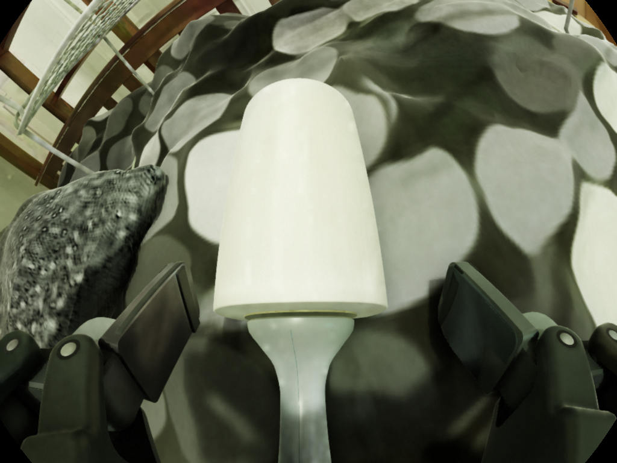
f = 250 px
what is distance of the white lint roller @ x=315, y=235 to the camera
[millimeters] 66 millimeters.
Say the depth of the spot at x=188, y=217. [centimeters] Somewhere near 15.5 centimeters.
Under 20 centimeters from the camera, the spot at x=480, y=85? Yes
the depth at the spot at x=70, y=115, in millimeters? 400 millimeters or so.
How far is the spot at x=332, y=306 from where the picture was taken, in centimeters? Around 6.5 centimeters.
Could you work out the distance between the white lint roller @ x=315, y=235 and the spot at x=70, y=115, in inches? I'd say 31.3 inches.
